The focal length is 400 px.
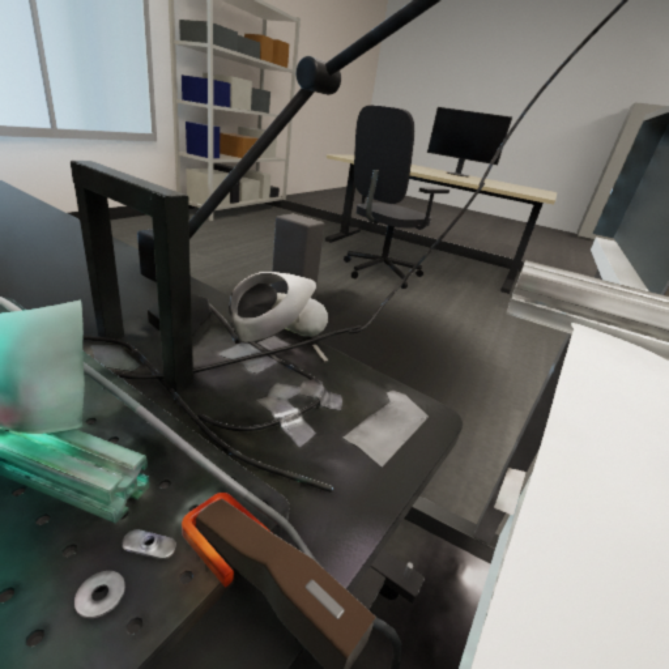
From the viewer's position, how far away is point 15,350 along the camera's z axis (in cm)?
19.4

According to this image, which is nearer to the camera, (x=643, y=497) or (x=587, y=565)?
(x=587, y=565)

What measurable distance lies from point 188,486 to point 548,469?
18.4cm

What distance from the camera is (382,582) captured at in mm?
919

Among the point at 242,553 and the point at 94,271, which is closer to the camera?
the point at 242,553

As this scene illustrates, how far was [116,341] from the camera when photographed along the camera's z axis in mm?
359

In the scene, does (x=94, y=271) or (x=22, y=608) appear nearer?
(x=22, y=608)

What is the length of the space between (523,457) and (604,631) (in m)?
0.941

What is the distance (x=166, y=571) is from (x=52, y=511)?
70mm

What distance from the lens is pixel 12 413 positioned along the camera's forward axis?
0.200 metres

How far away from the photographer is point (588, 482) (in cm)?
15.0

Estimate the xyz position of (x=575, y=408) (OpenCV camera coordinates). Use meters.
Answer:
(0.115, 0.035, 0.190)

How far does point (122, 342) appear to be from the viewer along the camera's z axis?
0.358 metres

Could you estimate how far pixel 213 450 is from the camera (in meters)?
0.253

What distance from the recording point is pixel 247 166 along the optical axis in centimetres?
47.4

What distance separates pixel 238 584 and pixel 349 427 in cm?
13.6

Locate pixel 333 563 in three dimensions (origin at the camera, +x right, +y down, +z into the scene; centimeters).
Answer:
(0.0, 12.3, 21.4)
